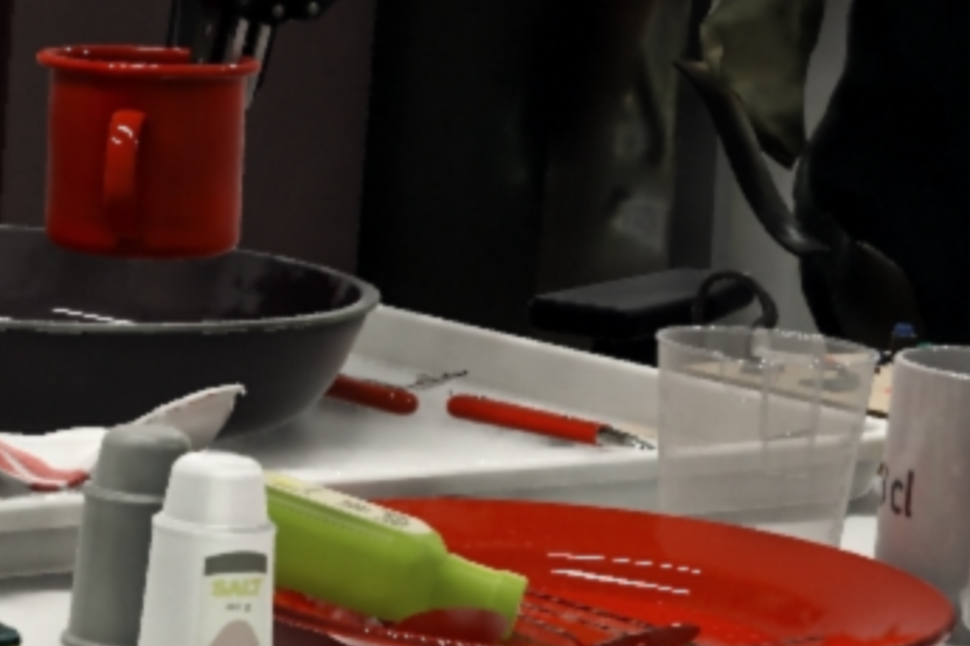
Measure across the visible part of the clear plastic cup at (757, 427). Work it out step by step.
Real size ≈ 7.5 cm
Edges: (658, 408), (859, 447)
Size in pixels = √((859 - 658)² + (447 - 408)²) = 205 px
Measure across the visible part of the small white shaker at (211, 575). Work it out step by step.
Real size ≈ 3.9 cm
Edges: (146, 575), (272, 575)
Size in pixels = 272 - 146 = 126 px
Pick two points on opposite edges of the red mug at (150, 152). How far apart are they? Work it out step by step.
Real size ≈ 8.0 cm
Edges: (48, 148), (241, 157)
Size in pixels = √((241 - 48)² + (157 - 148)²) = 193 px
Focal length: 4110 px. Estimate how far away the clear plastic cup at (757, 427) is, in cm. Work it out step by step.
Distance = focal length · real size / size in pixels = 4110 · 7.5 / 205 = 150.4 cm
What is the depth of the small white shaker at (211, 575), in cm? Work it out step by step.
Distance = focal length · real size / size in pixels = 4110 · 3.9 / 126 = 127.2 cm
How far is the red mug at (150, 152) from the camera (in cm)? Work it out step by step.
Distance = focal length · real size / size in pixels = 4110 · 8.0 / 193 = 170.4 cm
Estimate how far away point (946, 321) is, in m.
2.795
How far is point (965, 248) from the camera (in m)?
2.783
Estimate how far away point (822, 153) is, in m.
2.843
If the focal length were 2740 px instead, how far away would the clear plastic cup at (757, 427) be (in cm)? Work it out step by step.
Distance = focal length · real size / size in pixels = 2740 · 7.5 / 205 = 100.2 cm
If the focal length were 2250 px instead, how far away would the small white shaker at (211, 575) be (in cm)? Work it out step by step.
Distance = focal length · real size / size in pixels = 2250 · 3.9 / 126 = 69.6 cm
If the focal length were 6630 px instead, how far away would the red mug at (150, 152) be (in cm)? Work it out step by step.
Distance = focal length · real size / size in pixels = 6630 · 8.0 / 193 = 274.8 cm
